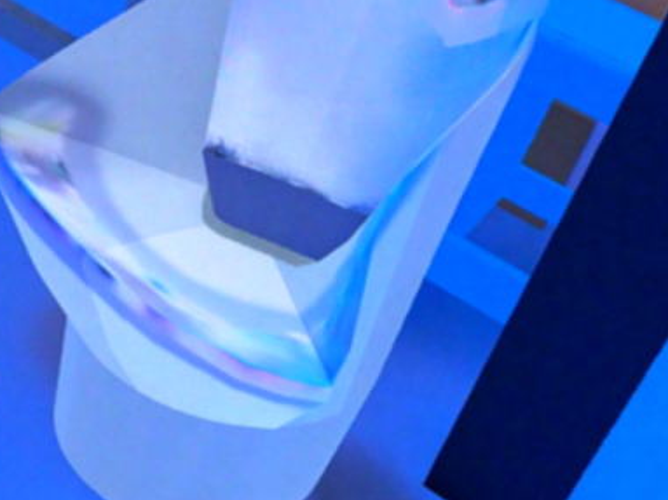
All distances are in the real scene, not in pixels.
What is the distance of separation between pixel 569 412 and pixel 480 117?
0.389 meters

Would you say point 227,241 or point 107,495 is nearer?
point 227,241

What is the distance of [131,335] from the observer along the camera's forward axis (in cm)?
77.1

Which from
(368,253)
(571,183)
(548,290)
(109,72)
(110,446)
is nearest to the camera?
(368,253)

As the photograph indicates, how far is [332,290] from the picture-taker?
2.673ft

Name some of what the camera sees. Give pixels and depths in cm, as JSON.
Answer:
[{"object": "white container", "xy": [396, 53], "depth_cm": 85.5}]

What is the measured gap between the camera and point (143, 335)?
74.7cm

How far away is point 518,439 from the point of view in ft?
3.829

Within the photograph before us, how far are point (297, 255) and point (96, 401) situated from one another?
0.229 m

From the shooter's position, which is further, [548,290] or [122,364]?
[548,290]

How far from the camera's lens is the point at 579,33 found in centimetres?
133.7

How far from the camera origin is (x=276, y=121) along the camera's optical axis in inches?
35.73

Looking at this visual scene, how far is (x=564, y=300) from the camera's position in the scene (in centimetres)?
109.3

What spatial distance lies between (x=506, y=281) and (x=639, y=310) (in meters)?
0.340

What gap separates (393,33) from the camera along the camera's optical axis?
2.788 feet

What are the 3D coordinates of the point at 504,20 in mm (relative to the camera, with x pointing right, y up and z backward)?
(134, 182, -876)

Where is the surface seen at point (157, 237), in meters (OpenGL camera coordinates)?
(-0.138, 0.010, -0.849)

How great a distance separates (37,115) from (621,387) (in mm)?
618
